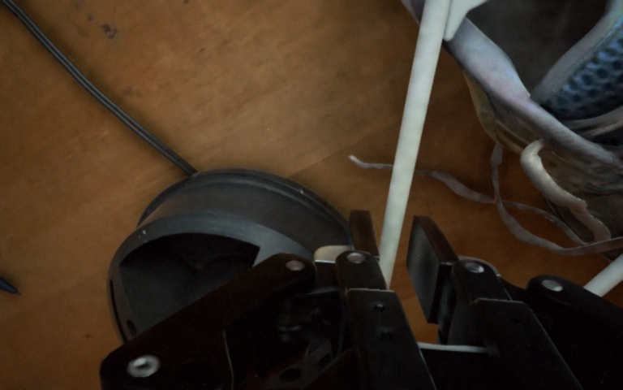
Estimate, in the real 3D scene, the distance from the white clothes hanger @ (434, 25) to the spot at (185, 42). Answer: ~16.7 centimetres
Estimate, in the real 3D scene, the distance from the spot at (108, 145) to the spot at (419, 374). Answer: ~27.4 centimetres
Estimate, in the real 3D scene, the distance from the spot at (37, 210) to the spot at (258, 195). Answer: ~18.4 centimetres
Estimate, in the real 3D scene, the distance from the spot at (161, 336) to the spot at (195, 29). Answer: ~20.3 centimetres
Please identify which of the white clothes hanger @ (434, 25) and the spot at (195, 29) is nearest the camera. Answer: the white clothes hanger @ (434, 25)
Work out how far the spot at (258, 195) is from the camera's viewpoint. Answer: ~26.8 centimetres
